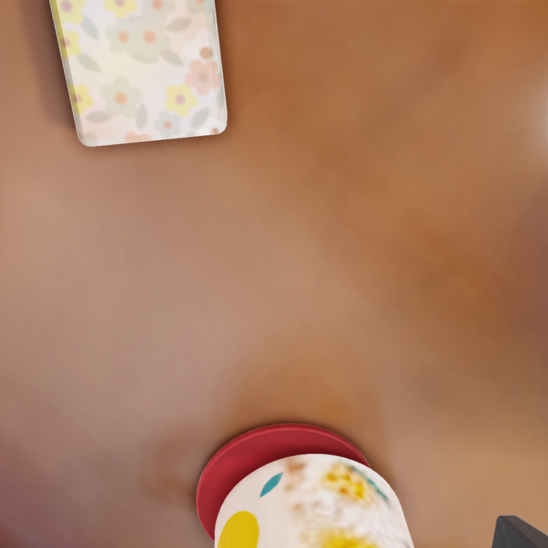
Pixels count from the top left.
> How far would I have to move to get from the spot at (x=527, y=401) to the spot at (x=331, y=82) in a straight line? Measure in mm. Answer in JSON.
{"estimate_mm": 181}
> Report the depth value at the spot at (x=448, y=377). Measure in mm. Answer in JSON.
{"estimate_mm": 308}
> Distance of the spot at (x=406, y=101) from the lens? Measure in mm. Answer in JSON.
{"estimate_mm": 255}
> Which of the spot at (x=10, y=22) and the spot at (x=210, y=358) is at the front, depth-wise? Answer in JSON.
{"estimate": "spot at (x=10, y=22)"}
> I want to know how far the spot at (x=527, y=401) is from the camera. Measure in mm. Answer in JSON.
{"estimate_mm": 317}
